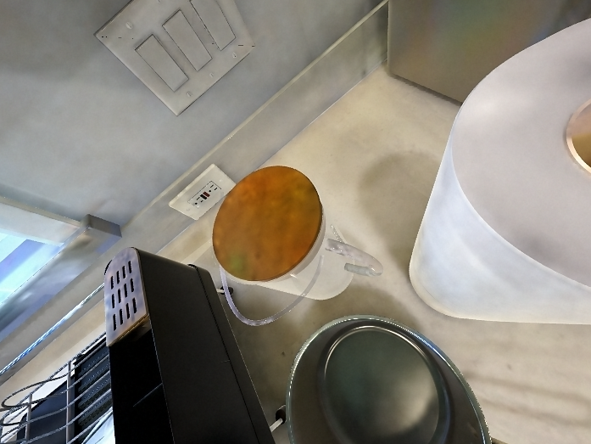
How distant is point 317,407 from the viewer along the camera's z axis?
0.975ft

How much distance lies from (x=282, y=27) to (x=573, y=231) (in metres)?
0.44

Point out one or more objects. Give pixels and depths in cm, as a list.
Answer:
- dish rack [152, 340]: 28.2 cm
- glass pitcher [337, 270]: 27.6 cm

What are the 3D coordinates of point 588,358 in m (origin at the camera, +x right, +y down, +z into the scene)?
(0.307, 0.143, 0.248)

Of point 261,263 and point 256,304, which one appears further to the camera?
point 256,304

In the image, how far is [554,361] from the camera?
0.26m

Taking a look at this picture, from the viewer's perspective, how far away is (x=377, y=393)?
0.29 m

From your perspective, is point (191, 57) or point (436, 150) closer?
point (191, 57)

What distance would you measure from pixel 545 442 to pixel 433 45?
513 mm

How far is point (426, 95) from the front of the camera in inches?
17.13

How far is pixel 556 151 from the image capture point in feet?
0.27

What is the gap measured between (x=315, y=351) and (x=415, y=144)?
1.220 ft

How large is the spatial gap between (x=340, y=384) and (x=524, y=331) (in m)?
0.23

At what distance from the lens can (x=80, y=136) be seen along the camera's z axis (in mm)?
321

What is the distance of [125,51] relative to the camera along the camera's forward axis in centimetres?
28.4

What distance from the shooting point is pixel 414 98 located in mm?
443

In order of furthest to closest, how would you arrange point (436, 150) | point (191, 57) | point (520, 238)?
point (436, 150) > point (191, 57) > point (520, 238)

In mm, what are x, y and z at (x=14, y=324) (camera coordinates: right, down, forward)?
(-551, 200, 439)
